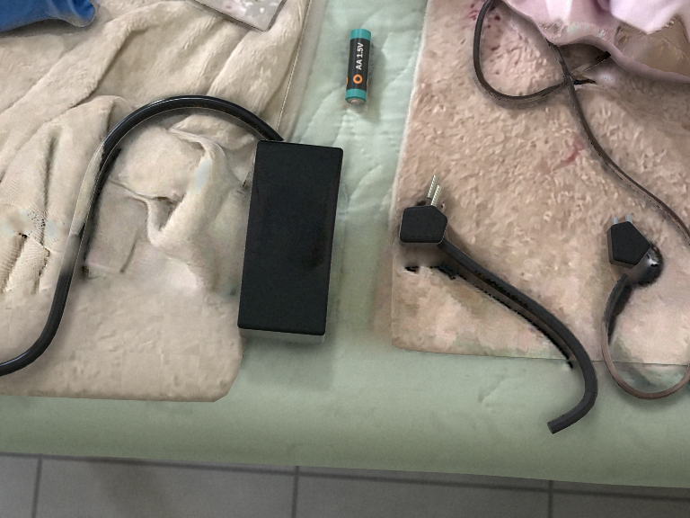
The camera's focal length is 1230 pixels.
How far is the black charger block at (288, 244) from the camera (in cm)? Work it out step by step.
Real span ≈ 12.4 cm
Edges: (279, 340), (299, 143)
Span in the image = √((299 - 279)² + (340 - 143)²) = 198 px
Depth = focal length · real span / span in the image = 1230 · 12.4 / 198 = 77.0 cm
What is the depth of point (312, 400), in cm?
77.5
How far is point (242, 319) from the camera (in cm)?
74.4
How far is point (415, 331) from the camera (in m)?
0.78
